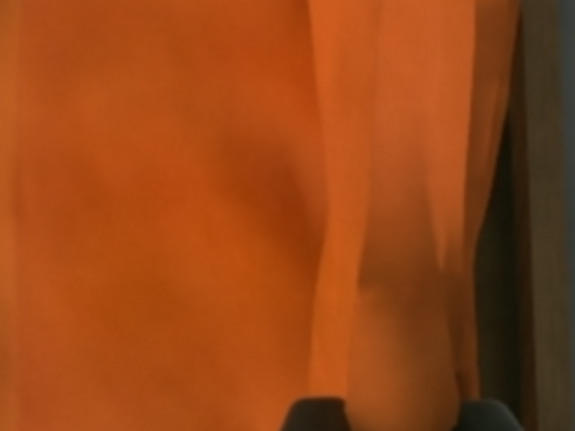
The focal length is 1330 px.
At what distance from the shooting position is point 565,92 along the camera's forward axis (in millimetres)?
317

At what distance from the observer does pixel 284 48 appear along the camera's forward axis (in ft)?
0.957

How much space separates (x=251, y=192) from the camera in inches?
11.64

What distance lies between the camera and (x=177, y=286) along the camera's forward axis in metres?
0.298

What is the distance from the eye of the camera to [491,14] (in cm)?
12.4

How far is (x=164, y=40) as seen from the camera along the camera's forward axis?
29.2cm

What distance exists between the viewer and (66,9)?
11.52 inches

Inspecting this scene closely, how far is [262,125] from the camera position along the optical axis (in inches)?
11.60

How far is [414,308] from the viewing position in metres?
0.114
